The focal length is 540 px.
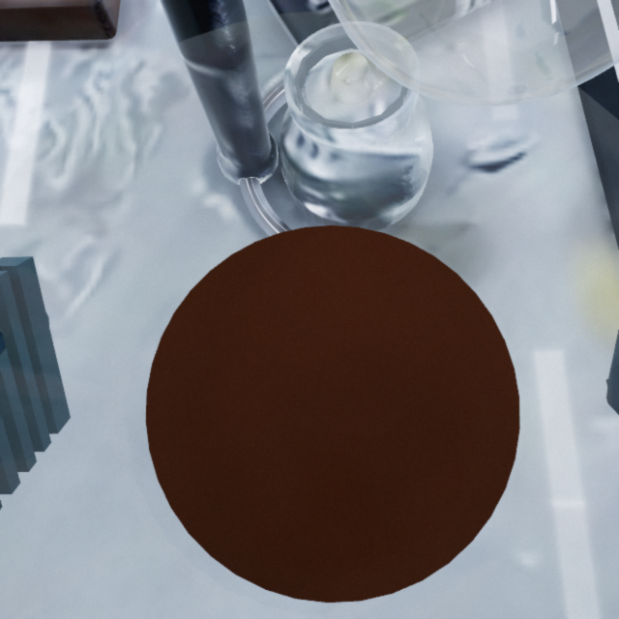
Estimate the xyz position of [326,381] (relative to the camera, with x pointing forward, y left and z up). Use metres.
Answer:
(0.099, -0.003, -0.013)

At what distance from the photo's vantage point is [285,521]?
0.303 feet

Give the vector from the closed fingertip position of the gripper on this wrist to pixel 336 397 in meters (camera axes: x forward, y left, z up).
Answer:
(0.027, -0.002, -0.013)

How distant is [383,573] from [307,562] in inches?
0.51

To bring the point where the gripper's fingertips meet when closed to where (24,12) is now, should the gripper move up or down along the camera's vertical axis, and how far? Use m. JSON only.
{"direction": "up", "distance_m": 0.146}

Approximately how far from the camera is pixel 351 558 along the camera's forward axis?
90 mm

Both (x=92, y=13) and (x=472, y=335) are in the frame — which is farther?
(x=92, y=13)

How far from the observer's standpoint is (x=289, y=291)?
0.105m

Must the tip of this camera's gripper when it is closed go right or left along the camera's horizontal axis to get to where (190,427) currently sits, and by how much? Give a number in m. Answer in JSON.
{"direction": "left", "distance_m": 0.024}

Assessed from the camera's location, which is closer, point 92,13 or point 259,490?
point 259,490

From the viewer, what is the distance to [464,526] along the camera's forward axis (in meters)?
0.091

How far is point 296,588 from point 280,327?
0.045 metres

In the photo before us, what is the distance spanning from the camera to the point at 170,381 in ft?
0.329

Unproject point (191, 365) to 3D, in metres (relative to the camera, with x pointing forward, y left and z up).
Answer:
(0.101, 0.022, -0.010)

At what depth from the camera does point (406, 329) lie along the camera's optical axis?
0.102 m

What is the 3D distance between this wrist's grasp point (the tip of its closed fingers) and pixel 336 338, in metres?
0.030

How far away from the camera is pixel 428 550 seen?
90 mm

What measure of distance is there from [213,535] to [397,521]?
0.032 meters

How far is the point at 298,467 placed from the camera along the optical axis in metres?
0.095

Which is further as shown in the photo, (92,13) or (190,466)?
(92,13)

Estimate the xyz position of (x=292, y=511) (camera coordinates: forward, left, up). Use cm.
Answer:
(9.3, 0.3, -3.5)

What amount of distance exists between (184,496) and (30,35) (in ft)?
0.896

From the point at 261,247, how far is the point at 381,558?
0.061 meters

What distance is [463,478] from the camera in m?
0.093
